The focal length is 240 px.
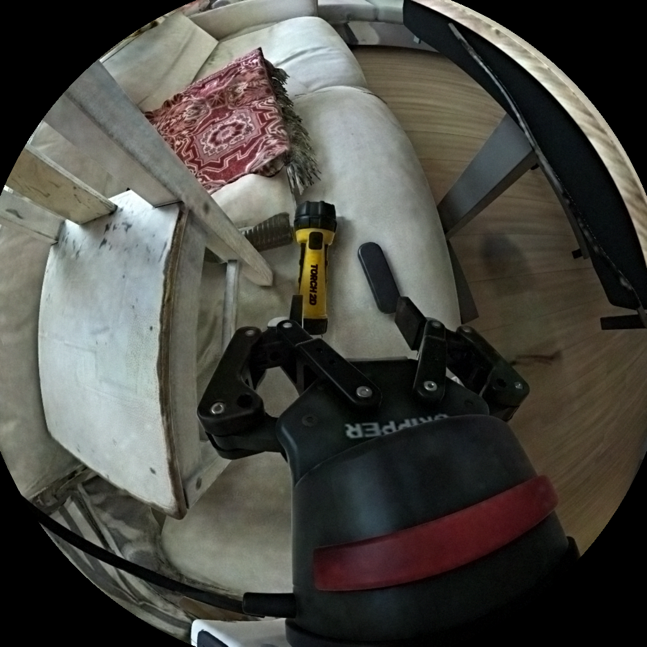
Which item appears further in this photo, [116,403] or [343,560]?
[116,403]

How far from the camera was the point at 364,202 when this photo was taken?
0.356 metres

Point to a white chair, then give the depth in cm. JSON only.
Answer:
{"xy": [105, 333], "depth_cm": 14.1}

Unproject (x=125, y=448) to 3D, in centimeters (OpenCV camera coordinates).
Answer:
(-16.9, 10.7, 13.4)

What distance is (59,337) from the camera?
0.146m

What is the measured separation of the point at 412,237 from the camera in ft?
1.154

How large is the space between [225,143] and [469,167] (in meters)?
0.489

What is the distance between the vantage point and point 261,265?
36.2 centimetres

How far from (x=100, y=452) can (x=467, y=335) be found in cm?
32.1

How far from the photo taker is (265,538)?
202mm

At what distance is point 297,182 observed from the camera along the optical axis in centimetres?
35.4

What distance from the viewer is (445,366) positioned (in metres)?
0.088

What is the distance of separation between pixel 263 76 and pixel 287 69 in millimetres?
316

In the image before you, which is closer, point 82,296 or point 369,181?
point 82,296

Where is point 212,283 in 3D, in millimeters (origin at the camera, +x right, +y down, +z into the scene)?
(-223, -81, 442)

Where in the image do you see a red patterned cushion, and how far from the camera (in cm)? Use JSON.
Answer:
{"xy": [216, 117], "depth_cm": 32.6}

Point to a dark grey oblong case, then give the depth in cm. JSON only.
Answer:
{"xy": [376, 280], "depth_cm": 33.5}

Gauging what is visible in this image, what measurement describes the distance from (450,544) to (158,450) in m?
0.193

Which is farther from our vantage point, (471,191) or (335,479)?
(471,191)

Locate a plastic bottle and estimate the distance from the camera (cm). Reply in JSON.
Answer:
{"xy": [279, 236], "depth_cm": 37.4}

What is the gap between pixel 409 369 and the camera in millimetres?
96
